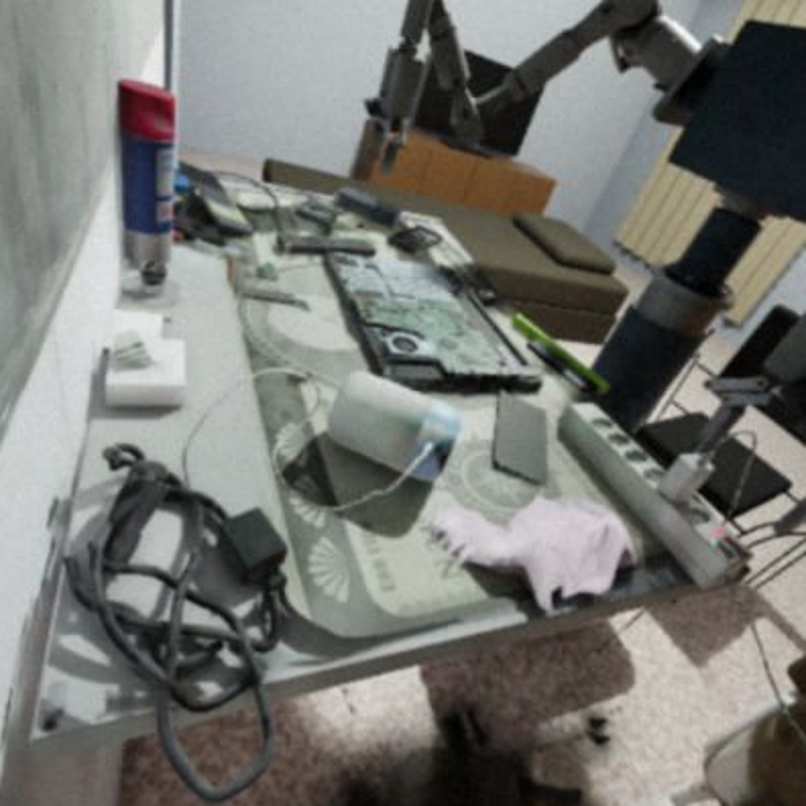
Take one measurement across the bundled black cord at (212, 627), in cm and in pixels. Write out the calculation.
Actual span ≈ 21.9 cm
Edges: (109, 445), (276, 740)
Apparent span = √((276 - 109)² + (740 - 445)²) = 339 px
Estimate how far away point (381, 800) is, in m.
0.897
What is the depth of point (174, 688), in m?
0.274
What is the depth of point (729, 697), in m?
1.293
